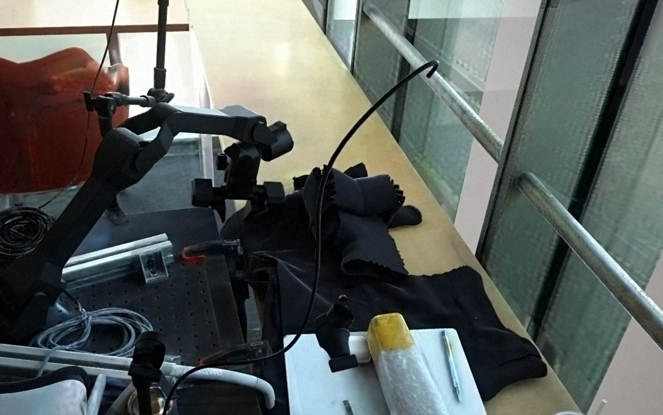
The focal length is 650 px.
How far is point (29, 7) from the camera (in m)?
2.361
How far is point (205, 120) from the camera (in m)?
1.093
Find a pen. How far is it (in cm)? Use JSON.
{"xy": [452, 365], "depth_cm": 104.7}
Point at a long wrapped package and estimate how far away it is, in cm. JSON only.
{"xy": [405, 391], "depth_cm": 93.7}
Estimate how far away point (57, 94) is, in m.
1.935
